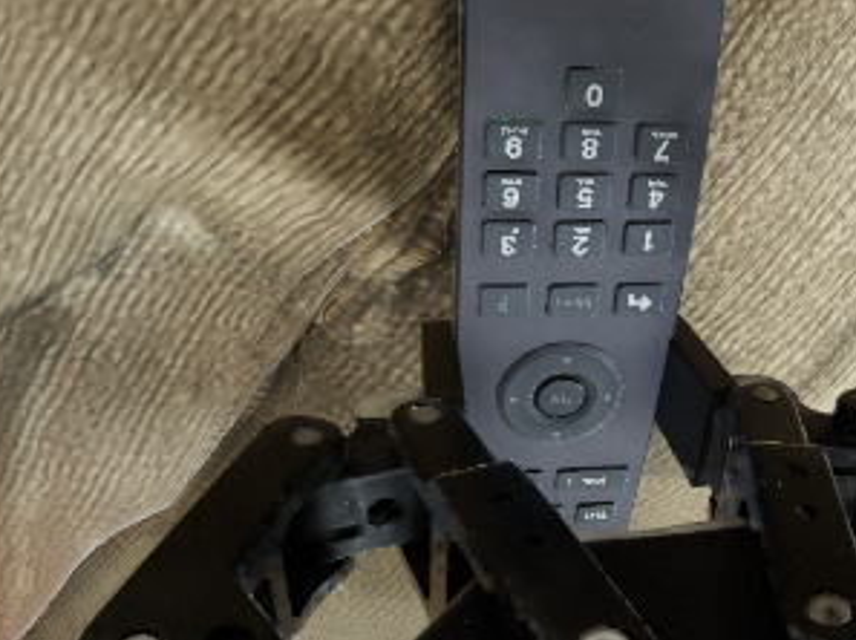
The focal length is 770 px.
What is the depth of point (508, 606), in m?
0.075
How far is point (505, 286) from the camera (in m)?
0.144
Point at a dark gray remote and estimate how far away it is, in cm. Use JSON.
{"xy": [566, 116], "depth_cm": 12.9}
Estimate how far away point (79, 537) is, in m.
0.183
